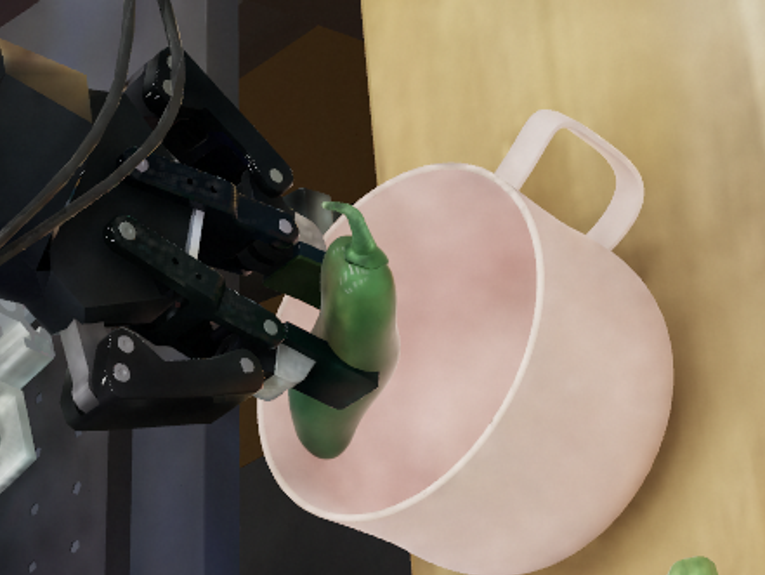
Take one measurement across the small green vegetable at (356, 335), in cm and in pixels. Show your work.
True size ~ 3.0 cm
Opposite edges: (312, 327), (400, 343)
Size in the image = sqrt((400 - 312)**2 + (343 - 327)**2) = 89 px
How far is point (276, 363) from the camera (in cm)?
81.6
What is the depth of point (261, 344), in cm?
81.1
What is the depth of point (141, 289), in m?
0.792
